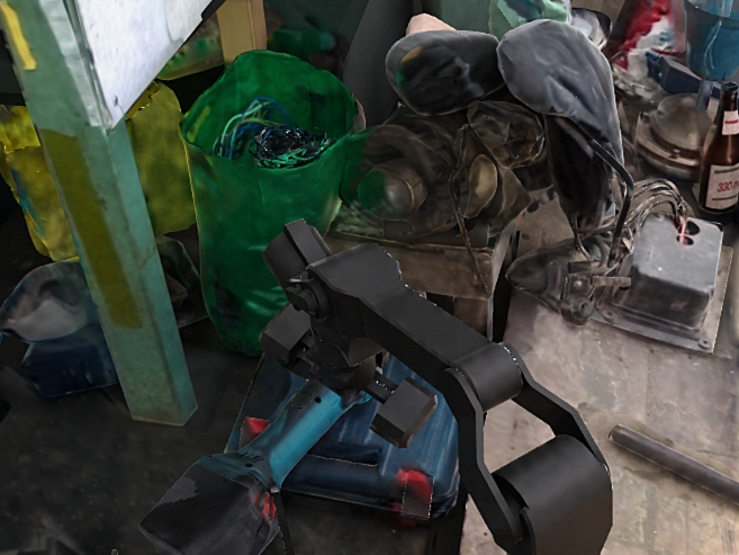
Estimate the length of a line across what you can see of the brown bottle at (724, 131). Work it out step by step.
True size: about 20.9 cm
Edge pixels: (715, 212), (731, 82)
Apparent size = sqrt((731 - 715)^2 + (212 - 82)^2) = 131 px
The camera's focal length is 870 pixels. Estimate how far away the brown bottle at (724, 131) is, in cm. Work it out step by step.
Depth = focal length * true size / apparent size = 870 * 20.9 / 131 = 138.8 cm
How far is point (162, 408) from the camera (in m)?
1.169
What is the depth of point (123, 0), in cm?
86.6
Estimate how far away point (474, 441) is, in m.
0.558
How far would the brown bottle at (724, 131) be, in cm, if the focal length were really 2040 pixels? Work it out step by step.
Depth = focal length * true size / apparent size = 2040 * 20.9 / 131 = 325.5 cm
